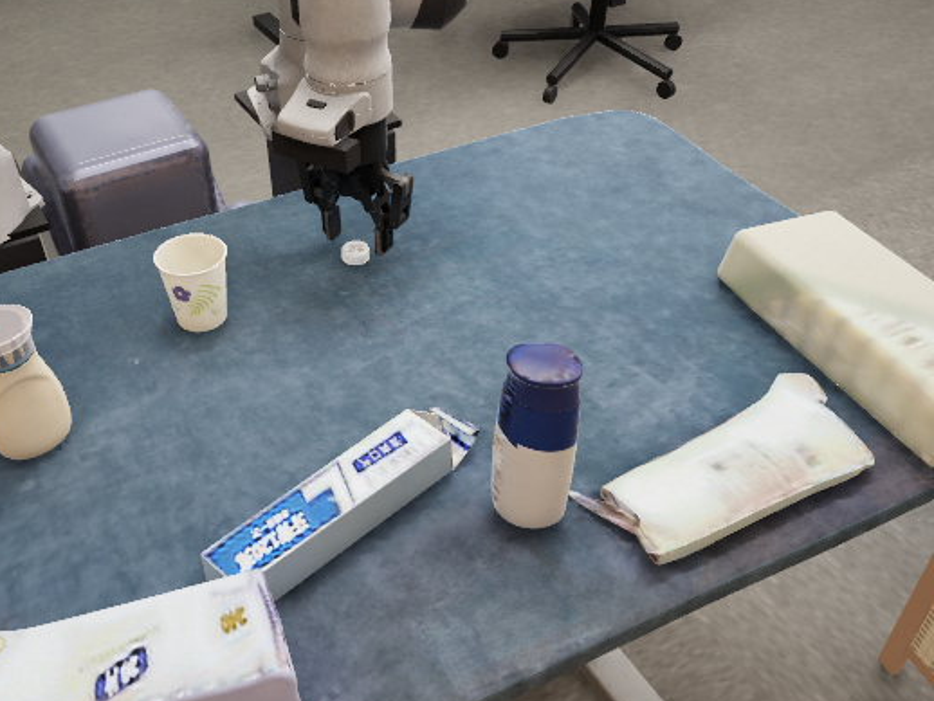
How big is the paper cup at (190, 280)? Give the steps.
Actual span ≈ 10.3 cm
Edges: (190, 234), (190, 331)
Apparent span = 331 - 234 = 97 px
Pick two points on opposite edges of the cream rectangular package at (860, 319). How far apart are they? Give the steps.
Actual span ≈ 13.8 cm
Edges: (818, 368), (910, 264)
Apparent span = √((910 - 818)² + (368 - 264)²) = 139 px
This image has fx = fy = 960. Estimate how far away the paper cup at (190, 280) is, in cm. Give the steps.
Distance from the camera = focal length × actual span / apparent span = 960 × 10.3 / 97 = 101.9 cm
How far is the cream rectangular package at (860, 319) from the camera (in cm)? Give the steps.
Distance from the camera = focal length × actual span / apparent span = 960 × 13.8 / 139 = 95.3 cm
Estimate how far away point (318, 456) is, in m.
0.880
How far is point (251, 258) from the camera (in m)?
1.117
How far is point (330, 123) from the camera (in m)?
0.916
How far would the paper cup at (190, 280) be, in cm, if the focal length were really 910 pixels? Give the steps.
Distance from the camera = focal length × actual span / apparent span = 910 × 10.3 / 97 = 96.6 cm
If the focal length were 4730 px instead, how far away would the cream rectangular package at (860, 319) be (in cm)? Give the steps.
Distance from the camera = focal length × actual span / apparent span = 4730 × 13.8 / 139 = 469.6 cm
